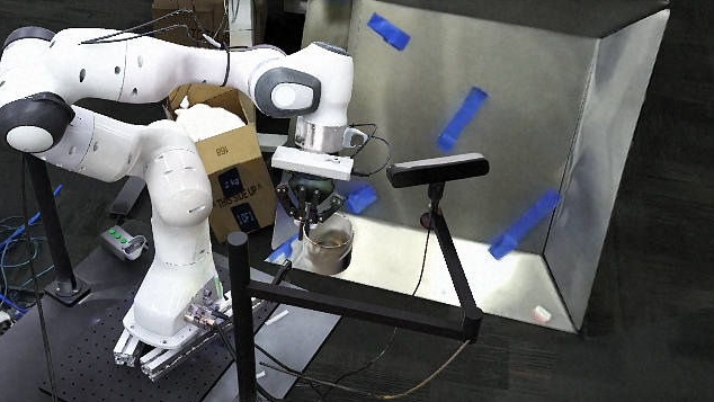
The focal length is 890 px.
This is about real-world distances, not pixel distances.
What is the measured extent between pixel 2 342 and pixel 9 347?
21mm

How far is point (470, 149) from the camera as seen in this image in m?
2.906

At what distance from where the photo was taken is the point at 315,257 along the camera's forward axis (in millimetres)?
1605

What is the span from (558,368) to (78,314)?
1557 mm

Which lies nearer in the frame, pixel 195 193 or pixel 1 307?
pixel 195 193

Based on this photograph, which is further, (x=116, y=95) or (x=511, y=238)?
(x=511, y=238)

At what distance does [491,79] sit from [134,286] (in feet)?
4.451

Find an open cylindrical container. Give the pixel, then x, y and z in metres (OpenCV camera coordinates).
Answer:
[324, 239], at (-0.061, 0.073, 1.691)

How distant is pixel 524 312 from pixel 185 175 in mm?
1675

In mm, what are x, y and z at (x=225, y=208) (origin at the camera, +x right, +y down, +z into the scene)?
(-450, 27, 3049)

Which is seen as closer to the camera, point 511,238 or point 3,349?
point 3,349

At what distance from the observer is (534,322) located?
2951mm

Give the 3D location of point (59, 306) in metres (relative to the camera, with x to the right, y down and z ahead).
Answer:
(-0.650, 0.231, 1.939)

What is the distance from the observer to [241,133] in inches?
116.95

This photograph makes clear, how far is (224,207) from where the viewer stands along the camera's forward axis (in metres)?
3.044

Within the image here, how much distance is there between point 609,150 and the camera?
2.683 m

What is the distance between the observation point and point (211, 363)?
1.823 m

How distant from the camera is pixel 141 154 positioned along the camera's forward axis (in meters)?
1.627
